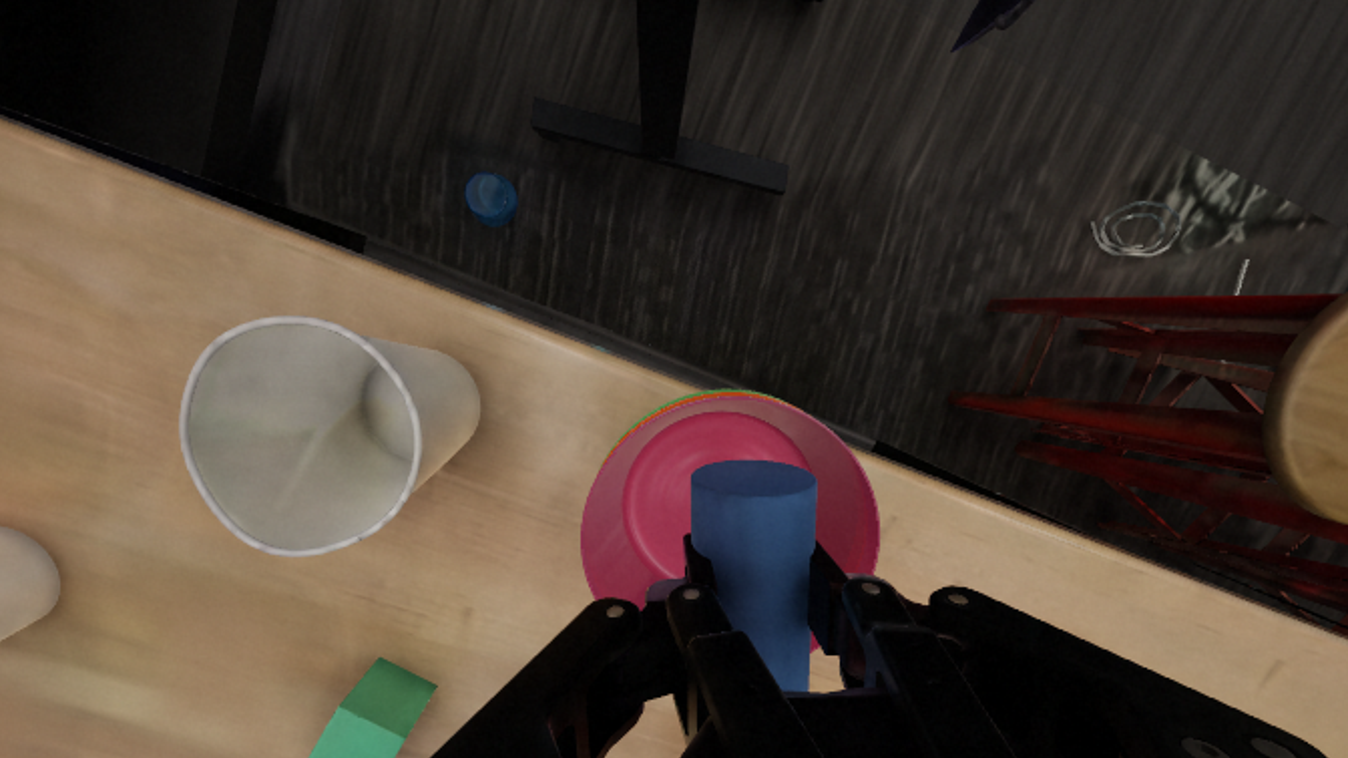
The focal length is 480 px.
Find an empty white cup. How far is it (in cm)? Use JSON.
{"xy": [268, 439], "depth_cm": 18.6}
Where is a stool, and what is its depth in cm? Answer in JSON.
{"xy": [1330, 421], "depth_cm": 60.2}
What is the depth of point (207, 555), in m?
0.256
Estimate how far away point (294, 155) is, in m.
1.135
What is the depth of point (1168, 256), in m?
1.225
